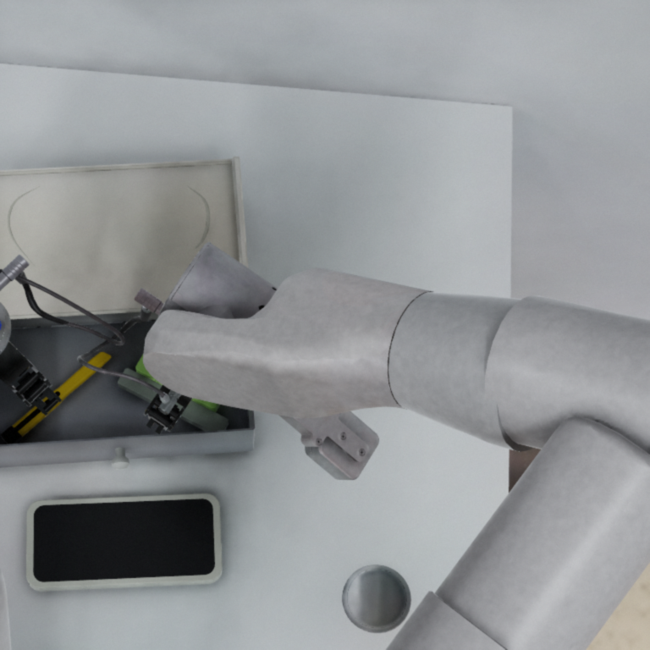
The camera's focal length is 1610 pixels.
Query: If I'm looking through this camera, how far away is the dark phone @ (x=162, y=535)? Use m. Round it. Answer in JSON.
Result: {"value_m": 1.4}
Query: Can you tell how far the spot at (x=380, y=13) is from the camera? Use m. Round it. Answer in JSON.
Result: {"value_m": 1.4}
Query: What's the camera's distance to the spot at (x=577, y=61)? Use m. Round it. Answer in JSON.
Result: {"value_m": 1.5}
